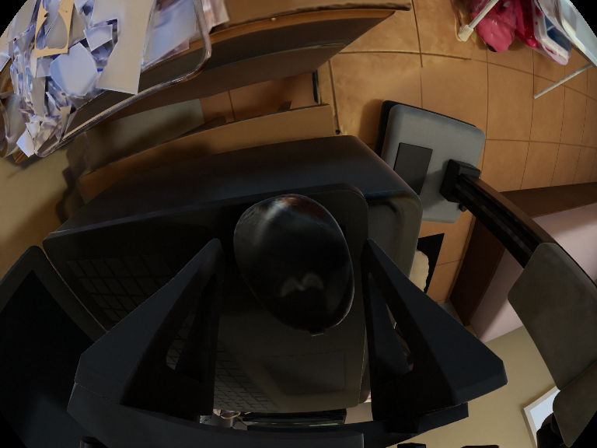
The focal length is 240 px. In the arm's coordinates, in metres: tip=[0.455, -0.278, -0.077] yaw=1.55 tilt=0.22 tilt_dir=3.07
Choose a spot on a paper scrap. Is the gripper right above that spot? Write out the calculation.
Paper scrap: pixel (130, 50)
Spot straight below the gripper: (292, 235)
Error right in the image ≈ -0.075 m
Error up in the image ≈ 0.095 m
Image right, in the arm's axes = (cos(yaw), sin(yaw)) = (cos(1.55), sin(1.55)) = (0.021, 1.000)
Image up, in the arm's axes = (-sin(yaw), cos(yaw)) = (-1.000, 0.021)
Move = error right × image right + error up × image up = -0.075 × (0.021, 1.000) + 0.095 × (-1.000, 0.021) = (-0.097, -0.073) m
Goal = tip + move = (0.455, -0.278) + (-0.097, -0.073) = (0.358, -0.351) m
Distance to move = √((-0.097)² + (-0.073)²) = 0.121 m
Lined up (within 0.02 m)? 0.121 ≥ 0.02, so no
